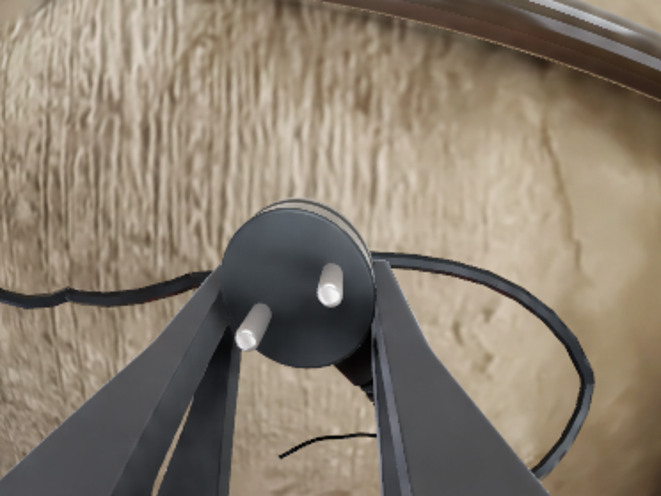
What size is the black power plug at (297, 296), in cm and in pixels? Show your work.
Real size ~ 3.7 cm
Opposite edges: (297, 367), (299, 197)
Size in pixels = sqrt((299 - 297)**2 + (367 - 197)**2) = 170 px
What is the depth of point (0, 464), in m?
0.240
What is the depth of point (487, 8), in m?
0.177
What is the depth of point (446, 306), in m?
0.224
